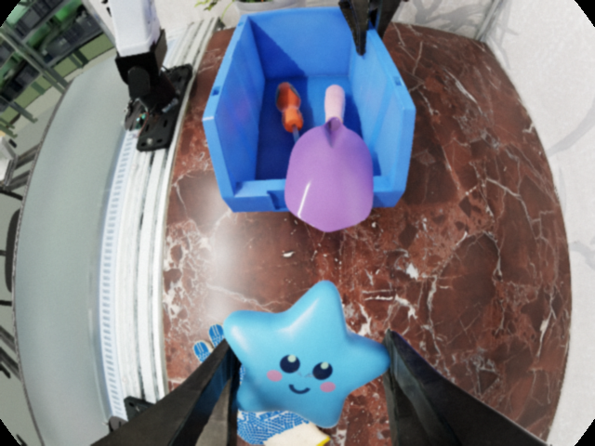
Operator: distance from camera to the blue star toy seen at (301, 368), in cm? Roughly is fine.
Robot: around 7 centimeters
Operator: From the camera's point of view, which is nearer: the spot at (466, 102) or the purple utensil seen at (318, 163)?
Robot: the purple utensil seen at (318, 163)
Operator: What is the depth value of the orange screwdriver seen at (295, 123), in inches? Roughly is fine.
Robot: around 9 inches
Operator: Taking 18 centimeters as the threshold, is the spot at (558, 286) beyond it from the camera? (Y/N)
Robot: Y
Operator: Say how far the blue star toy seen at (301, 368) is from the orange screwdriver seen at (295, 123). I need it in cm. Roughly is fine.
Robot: around 22 centimeters
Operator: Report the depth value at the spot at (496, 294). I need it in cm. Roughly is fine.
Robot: around 26 centimeters
